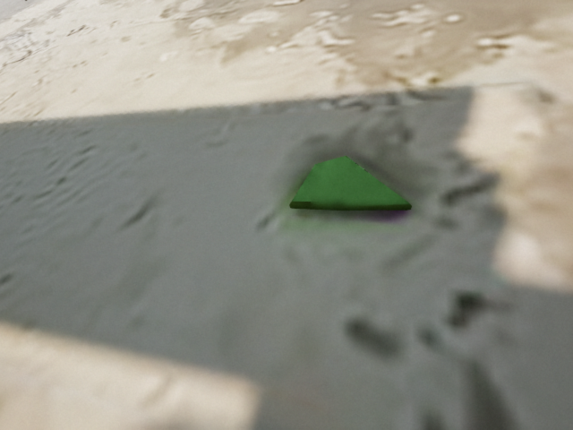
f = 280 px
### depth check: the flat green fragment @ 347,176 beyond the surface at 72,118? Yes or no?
no

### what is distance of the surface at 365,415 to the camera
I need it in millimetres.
approximately 54 millimetres

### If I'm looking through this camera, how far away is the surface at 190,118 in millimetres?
approximately 117 millimetres

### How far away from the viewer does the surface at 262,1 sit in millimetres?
approximately 165 millimetres

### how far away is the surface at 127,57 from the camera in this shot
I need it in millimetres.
approximately 163 millimetres

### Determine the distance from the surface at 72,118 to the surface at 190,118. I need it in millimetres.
approximately 71 millimetres

